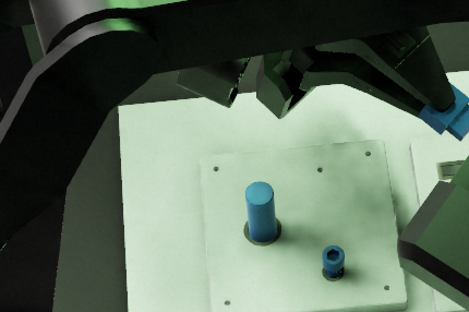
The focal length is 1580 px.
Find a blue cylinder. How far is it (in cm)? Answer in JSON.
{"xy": [260, 218], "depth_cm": 88.7}
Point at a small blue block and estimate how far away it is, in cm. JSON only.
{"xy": [461, 123], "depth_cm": 81.5}
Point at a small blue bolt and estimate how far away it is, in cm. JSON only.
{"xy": [332, 264], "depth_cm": 87.8}
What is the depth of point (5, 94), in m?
1.213
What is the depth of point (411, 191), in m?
0.929
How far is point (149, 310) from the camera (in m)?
0.904
